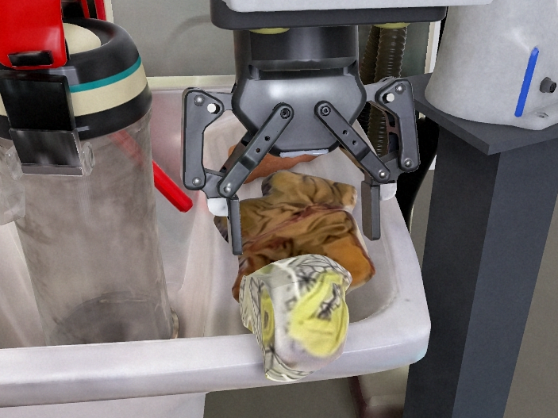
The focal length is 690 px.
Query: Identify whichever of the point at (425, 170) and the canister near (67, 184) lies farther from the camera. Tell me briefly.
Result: I think the point at (425, 170).
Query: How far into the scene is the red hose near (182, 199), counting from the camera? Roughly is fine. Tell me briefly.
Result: The red hose near (182, 199) sits about 34 inches away.
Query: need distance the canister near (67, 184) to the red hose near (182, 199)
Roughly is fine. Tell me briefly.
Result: Just about 9 inches.
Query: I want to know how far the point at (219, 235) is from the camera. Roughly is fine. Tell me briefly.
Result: The point at (219, 235) sits about 26 inches away.
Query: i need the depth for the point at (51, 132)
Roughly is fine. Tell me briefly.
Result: I'd estimate 24 inches.
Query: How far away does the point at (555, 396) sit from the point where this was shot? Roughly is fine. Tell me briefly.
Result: About 55 inches.
